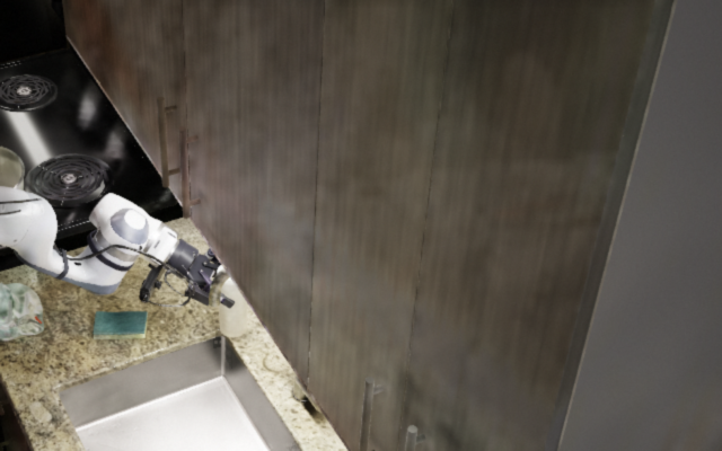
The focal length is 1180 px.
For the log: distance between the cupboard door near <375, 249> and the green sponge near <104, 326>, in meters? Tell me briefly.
I get 1.4 m.
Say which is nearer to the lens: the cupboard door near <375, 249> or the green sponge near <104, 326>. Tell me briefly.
Going with the cupboard door.
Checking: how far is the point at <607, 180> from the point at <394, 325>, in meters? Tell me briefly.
Straight line: 0.5 m.
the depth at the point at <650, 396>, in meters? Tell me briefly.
1.2 m.
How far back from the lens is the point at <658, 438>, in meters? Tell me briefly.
Approximately 1.3 m.
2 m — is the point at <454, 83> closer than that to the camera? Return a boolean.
True
